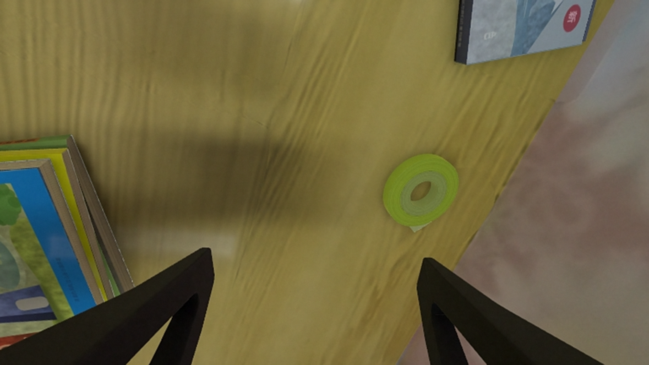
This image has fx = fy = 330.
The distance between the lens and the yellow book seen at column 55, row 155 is 18.3 cm.
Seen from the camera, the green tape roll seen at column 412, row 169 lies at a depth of 27.4 cm.
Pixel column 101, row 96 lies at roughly 20.1 cm from the camera.
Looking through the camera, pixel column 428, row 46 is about 23.9 cm away.
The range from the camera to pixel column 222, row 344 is 32.8 cm.
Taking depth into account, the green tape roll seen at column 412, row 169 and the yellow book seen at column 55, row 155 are 24.0 cm apart.
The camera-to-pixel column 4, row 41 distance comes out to 17.7 cm.
